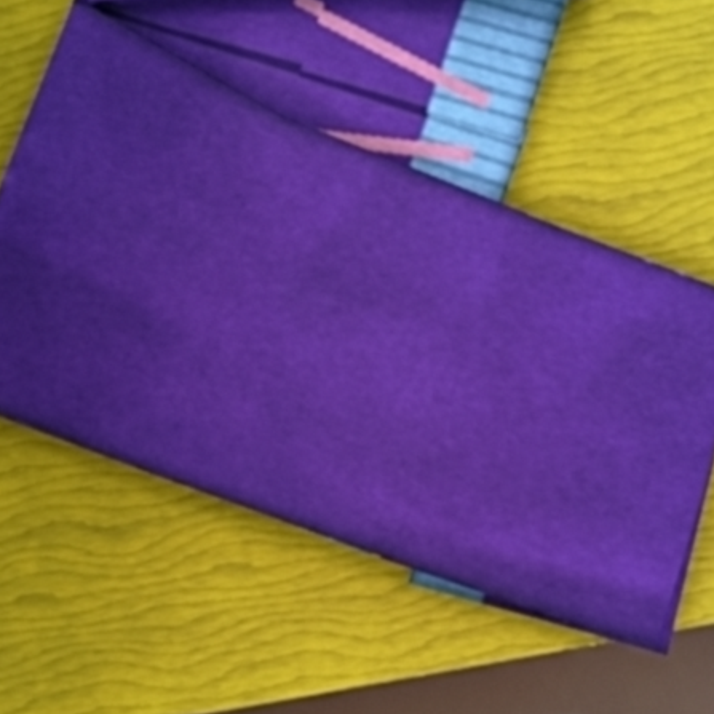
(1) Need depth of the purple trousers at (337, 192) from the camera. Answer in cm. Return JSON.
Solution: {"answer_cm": 45.1}
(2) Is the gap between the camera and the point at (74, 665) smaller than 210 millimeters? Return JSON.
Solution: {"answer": false}
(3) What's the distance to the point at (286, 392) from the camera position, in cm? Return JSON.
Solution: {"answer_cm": 44.2}
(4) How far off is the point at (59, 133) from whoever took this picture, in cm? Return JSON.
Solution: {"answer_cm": 46.4}
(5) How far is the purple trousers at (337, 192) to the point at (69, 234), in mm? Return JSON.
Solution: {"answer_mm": 89}
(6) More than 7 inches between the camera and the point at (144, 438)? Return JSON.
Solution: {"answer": true}
